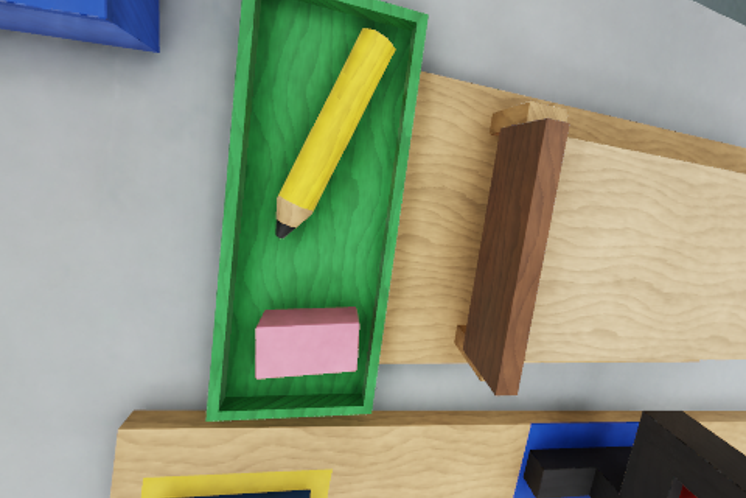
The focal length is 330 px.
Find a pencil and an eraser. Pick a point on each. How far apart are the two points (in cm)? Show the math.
Pencil: pixel (296, 195), depth ≈ 11.3 cm
Eraser: pixel (278, 332), depth ≈ 11.6 cm
Difference in the image plane ≈ 4.9 cm
Depth difference = 11.6 - 11.3 = 0.3 cm
Distance = √(difference in the image plane² + depth difference²) = √(4.9² + 0.3²) = 4.9 cm
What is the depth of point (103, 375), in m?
0.124
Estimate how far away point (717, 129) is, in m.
0.181
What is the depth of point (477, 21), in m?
0.140
